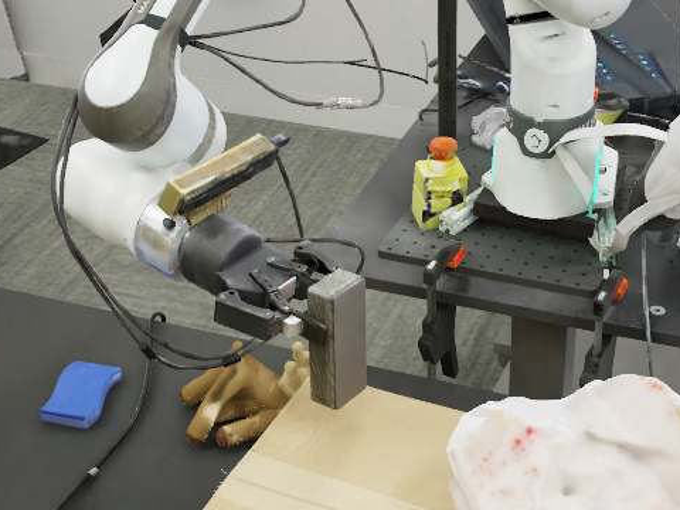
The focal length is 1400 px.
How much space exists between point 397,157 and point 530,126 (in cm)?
36.2

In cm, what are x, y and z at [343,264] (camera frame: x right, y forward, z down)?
(0.5, 188.4, 1.2)

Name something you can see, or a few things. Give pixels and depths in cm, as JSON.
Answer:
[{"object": "grey block", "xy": [342, 312], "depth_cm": 127.8}, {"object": "wavy blue block", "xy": [88, 384], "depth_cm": 182.8}, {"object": "yellow stop switch", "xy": [441, 166], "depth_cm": 189.9}]

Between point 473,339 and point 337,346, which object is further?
point 473,339

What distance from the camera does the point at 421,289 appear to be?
6.011 ft

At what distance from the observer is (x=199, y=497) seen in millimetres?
1666

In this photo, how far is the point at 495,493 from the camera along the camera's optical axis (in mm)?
1158

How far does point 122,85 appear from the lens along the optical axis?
1.312 meters

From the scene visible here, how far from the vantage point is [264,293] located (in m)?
1.317

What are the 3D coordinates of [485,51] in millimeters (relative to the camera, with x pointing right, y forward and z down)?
(257, 2472, -360)

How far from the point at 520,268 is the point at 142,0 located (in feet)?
2.288

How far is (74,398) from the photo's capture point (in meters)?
1.803

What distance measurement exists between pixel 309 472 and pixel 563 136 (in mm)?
702

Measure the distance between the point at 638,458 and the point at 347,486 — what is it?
26.8 cm

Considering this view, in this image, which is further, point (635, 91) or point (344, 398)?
point (635, 91)

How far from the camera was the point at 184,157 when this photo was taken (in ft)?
4.581

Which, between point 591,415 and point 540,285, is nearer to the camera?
point 591,415

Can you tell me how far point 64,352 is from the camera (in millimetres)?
1928
